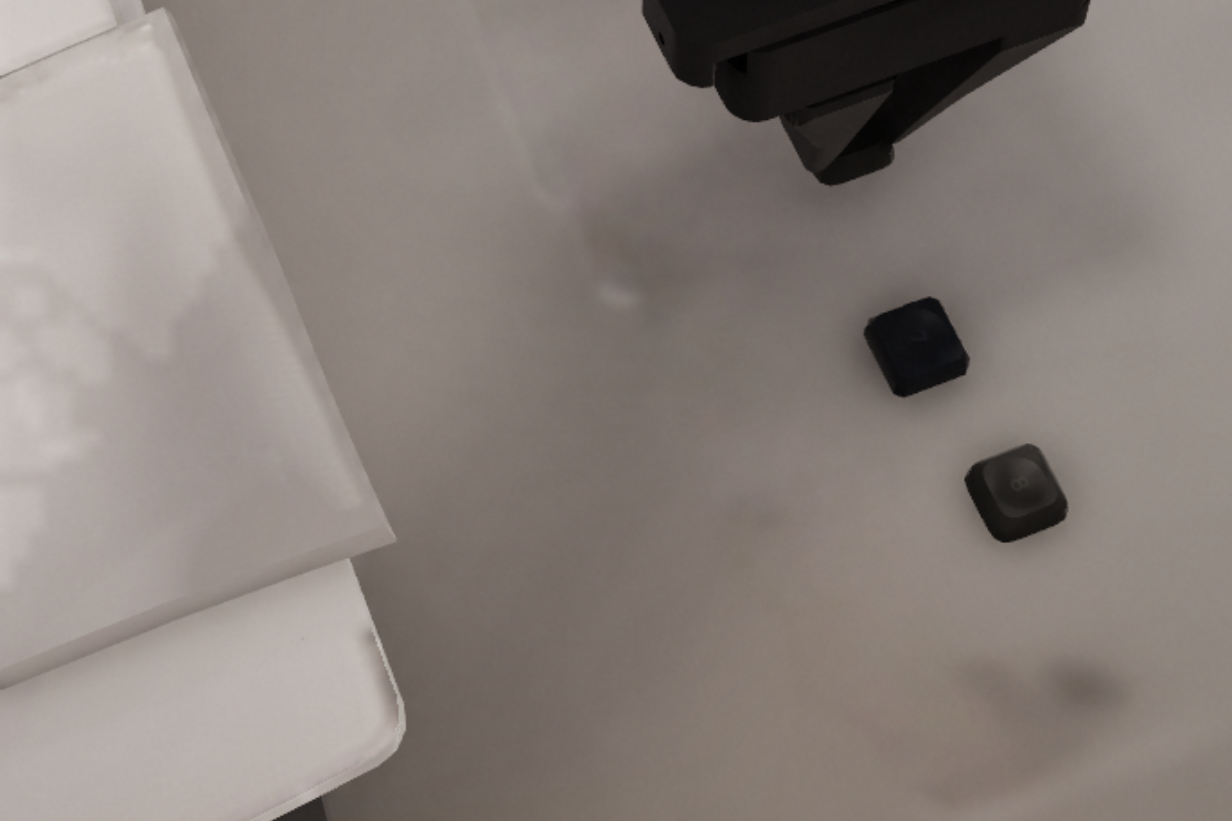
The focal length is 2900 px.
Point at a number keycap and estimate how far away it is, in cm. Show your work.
Location: (907, 363)
Edges: (897, 307), (936, 386)
Apparent size = √((936 - 897)² + (386 - 307)²) = 88 px
Actual size ≈ 1.9 cm
Distance from the camera = focal length · actual size / apparent size = 2900 · 1.9 / 88 = 62.6 cm
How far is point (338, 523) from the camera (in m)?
0.421
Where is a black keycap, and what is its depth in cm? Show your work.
Location: (1001, 498)
Edges: (996, 453), (1036, 531)
Apparent size = √((1036 - 996)² + (531 - 453)²) = 88 px
Actual size ≈ 1.8 cm
Distance from the camera = focal length · actual size / apparent size = 2900 · 1.8 / 88 = 59.3 cm
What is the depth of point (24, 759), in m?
0.420
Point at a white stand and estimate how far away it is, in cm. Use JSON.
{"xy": [99, 778], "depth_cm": 41.7}
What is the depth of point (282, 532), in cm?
42.2
